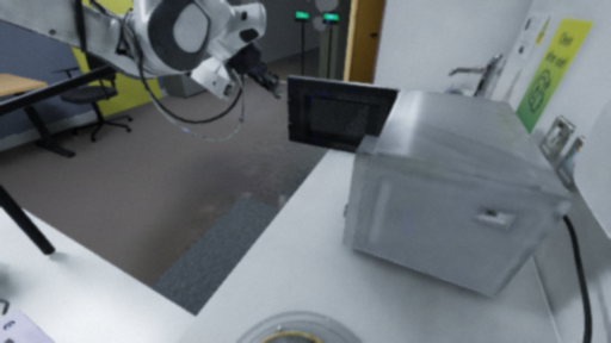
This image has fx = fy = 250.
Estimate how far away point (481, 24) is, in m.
1.107
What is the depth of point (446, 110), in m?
0.576
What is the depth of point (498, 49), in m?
1.125
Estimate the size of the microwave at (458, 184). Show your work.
Actual size ≈ 75.4 cm
Edge pixels: (287, 125), (559, 220)
Apparent size = √((559 − 287)² + (220 − 125)²) = 288 px
